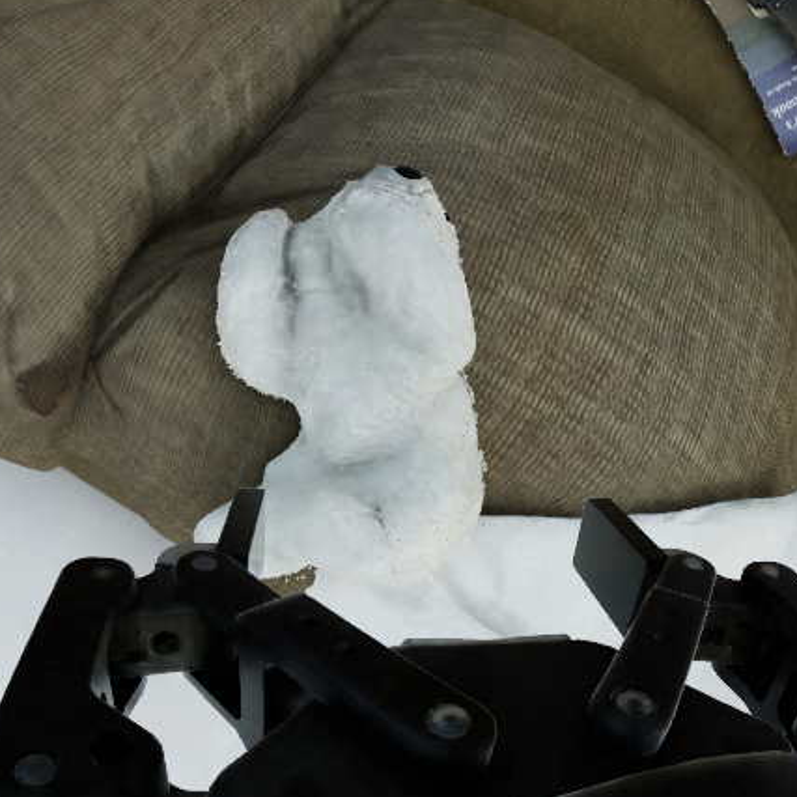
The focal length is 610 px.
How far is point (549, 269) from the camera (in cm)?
29.5
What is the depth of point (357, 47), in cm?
38.0
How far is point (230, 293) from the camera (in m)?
0.25
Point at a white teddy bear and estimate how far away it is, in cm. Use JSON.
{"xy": [404, 325], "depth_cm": 20.8}
